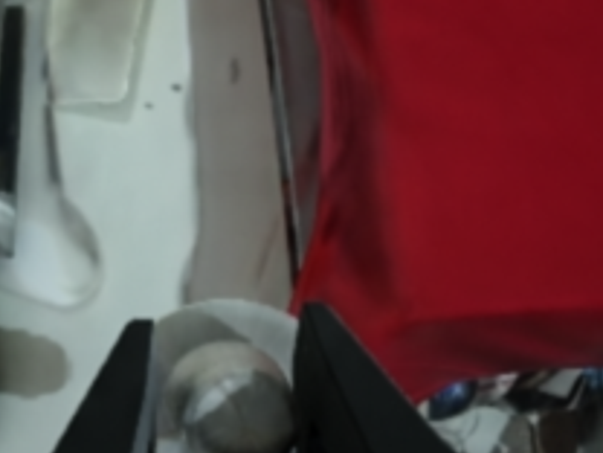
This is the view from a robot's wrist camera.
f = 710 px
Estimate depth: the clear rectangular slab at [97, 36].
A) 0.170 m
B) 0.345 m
B)
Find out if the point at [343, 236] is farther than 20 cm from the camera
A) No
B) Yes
B)
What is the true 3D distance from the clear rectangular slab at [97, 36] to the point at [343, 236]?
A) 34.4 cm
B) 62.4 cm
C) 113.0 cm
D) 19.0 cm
D)
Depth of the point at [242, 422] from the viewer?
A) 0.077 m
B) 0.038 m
A)
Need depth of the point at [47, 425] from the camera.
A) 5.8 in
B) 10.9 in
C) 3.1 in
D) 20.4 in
B)
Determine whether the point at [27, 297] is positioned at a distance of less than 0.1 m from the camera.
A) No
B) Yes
A)
